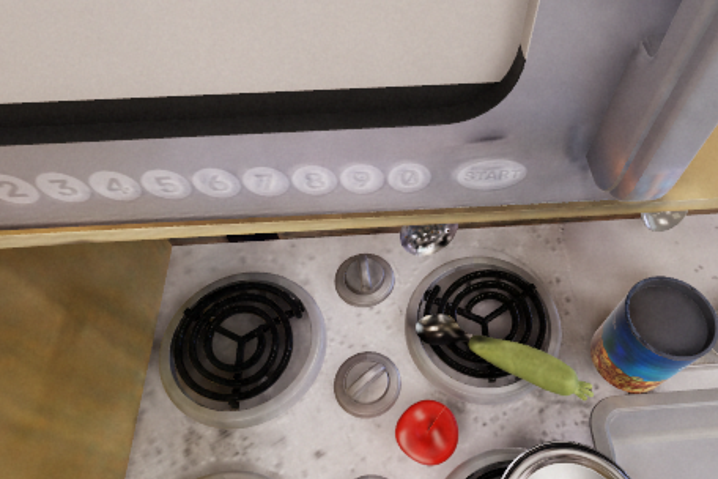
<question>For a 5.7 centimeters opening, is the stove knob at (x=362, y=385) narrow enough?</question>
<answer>Yes</answer>
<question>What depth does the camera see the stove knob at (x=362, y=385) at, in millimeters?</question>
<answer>It's roughly 376 millimeters from the lens.</answer>
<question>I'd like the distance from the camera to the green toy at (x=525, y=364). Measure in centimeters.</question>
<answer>About 37.3 centimeters.</answer>
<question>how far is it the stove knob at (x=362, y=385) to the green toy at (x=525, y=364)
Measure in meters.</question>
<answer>Somewhere around 0.125 meters.</answer>
